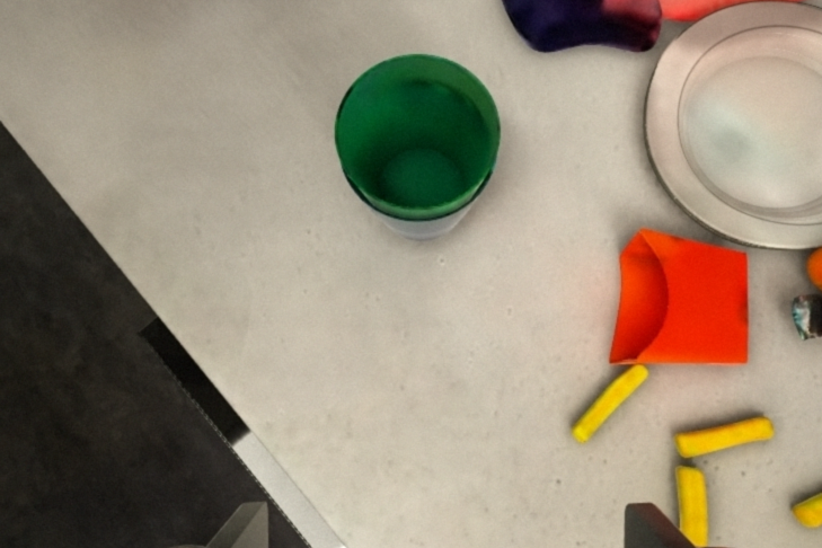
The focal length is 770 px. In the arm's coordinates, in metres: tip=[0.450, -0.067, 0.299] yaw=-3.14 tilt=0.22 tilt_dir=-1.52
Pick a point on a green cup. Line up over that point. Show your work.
Green cup: pixel (401, 117)
Spot straight below the gripper: (444, 493)
Offset right in the image ≈ -0.023 m
Offset up in the image ≈ 0.201 m
Image right, in the arm's axes = (cos(yaw), sin(yaw)) = (cos(-3.14), sin(-3.14)) = (-1.000, -0.002)
Image up, in the arm's axes = (-sin(yaw), cos(yaw)) = (0.002, -1.000)
Move = offset right × image right + offset up × image up = -0.023 × (-1.000, -0.002) + 0.201 × (0.002, -1.000) = (0.023, -0.201) m
New position = tip + move = (0.450, -0.067) + (0.023, -0.201) = (0.473, -0.268) m
Distance to move = √(0.023² + (-0.201)²) = 0.202 m
Lined up before moving (within 0.02 m)? 0.202 ≥ 0.02, so no
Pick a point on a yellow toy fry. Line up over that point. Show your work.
Yellow toy fry: pixel (636, 374)
Spot straight below the gripper: (444, 493)
Offset right in the image ≈ 0.108 m
Offset up in the image ≈ 0.065 m
Image right, in the arm's axes = (cos(yaw), sin(yaw)) = (cos(-3.14), sin(-3.14)) = (-1.000, -0.002)
Image up, in the arm's axes = (-sin(yaw), cos(yaw)) = (0.002, -1.000)
Move = offset right × image right + offset up × image up = 0.108 × (-1.000, -0.002) + 0.065 × (0.002, -1.000) = (-0.108, -0.065) m
New position = tip + move = (0.450, -0.067) + (-0.108, -0.065) = (0.342, -0.132) m
Distance to move = √((-0.108)² + (-0.065)²) = 0.126 m
Lined up before moving (within 0.02 m)? 0.126 ≥ 0.02, so no
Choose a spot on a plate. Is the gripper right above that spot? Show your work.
Plate: pixel (751, 174)
Spot straight below the gripper: (444, 493)
Offset right in the image ≈ 0.184 m
Offset up in the image ≈ 0.186 m
Image right, in the arm's axes = (cos(yaw), sin(yaw)) = (cos(-3.14), sin(-3.14)) = (-1.000, -0.002)
Image up, in the arm's axes = (-sin(yaw), cos(yaw)) = (0.002, -1.000)
Move = offset right × image right + offset up × image up = 0.184 × (-1.000, -0.002) + 0.186 × (0.002, -1.000) = (-0.184, -0.186) m
New position = tip + move = (0.450, -0.067) + (-0.184, -0.186) = (0.266, -0.253) m
Distance to move = √((-0.184)² + (-0.186)²) = 0.262 m
Lined up (within 0.02 m)? 0.262 ≥ 0.02, so no
